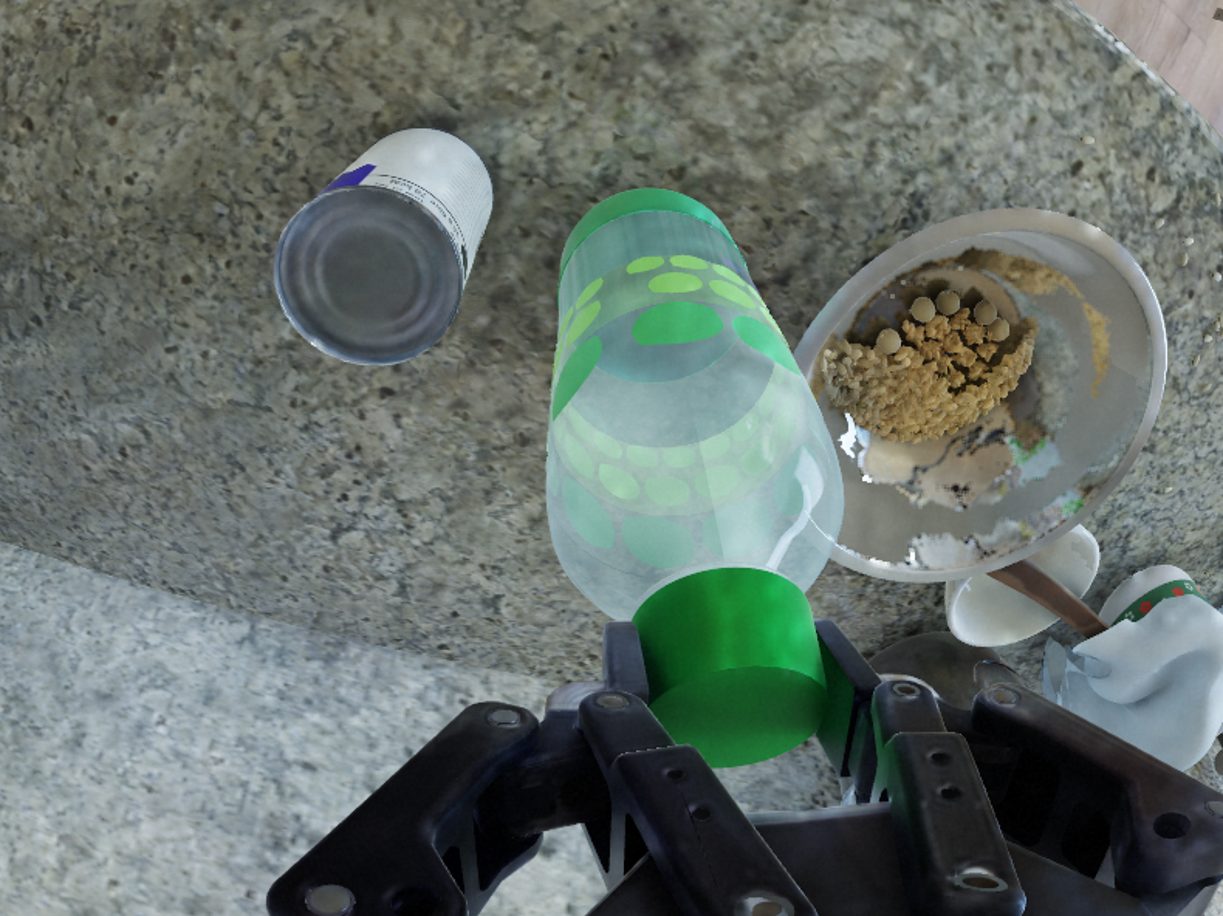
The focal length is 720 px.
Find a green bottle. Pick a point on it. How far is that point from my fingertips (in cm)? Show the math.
Where the fingertips would meet: pixel (717, 653), depth ≈ 16.7 cm
Green bottle: pixel (644, 491), depth ≈ 16.3 cm
Ahead = object depth - fingertip depth = 16.3 - 16.7 = -0.4 cm
Right of the fingertips ≈ -1.8 cm
Down from the fingertips ≈ -3.9 cm
Distance = √(ahead² + right² + down²) = √((-0.4)² + (-1.8)² + (-3.9)²) = 4.3 cm
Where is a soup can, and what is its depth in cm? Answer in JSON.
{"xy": [383, 223], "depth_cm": 24.1}
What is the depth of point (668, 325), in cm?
19.0
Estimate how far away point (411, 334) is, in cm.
27.2
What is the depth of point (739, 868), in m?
0.071
